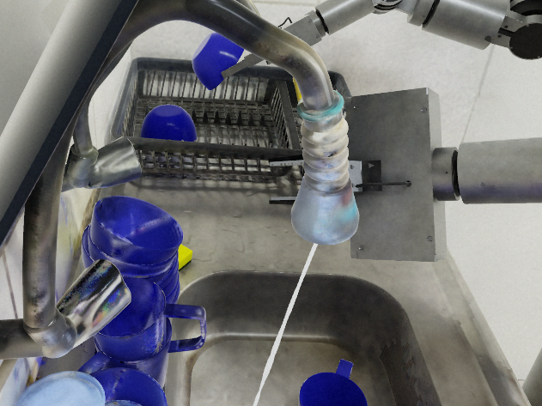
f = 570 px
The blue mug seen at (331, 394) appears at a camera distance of 74.7 centimetres.
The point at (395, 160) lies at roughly 49.5 centimetres from the camera.
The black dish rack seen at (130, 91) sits 102.7 centimetres from the camera.
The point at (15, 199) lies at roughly 17.6 centimetres from the camera.
